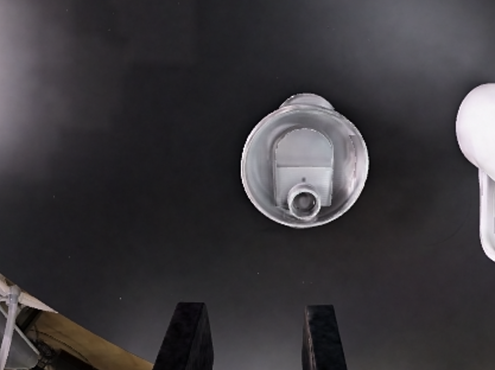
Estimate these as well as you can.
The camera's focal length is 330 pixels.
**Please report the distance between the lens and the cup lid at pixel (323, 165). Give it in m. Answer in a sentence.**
From where the picture was taken, the cup lid at pixel (323, 165) is about 0.225 m away.

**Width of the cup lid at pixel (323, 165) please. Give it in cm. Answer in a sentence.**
The estimated width of the cup lid at pixel (323, 165) is 8.7 cm.

